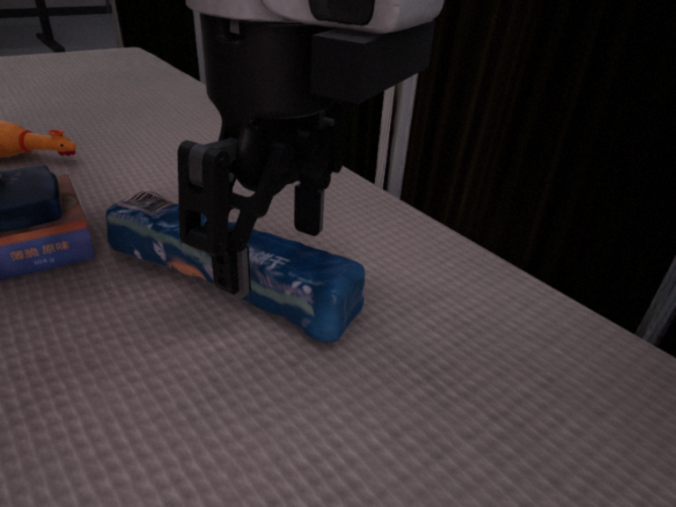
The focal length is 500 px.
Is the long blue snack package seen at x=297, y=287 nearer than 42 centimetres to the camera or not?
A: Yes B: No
A
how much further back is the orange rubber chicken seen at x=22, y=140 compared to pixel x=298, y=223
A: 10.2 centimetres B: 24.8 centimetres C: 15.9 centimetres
C
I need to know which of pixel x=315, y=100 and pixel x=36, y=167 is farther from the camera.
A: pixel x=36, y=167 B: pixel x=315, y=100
A
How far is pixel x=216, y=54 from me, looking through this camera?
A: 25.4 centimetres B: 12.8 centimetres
A
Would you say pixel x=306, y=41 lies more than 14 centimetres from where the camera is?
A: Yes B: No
A
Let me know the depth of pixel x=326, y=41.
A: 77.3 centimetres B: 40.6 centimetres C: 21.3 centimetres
C
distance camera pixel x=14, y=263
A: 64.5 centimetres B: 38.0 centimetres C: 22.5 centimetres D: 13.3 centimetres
B
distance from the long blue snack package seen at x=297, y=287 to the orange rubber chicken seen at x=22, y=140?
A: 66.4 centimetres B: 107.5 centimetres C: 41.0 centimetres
C
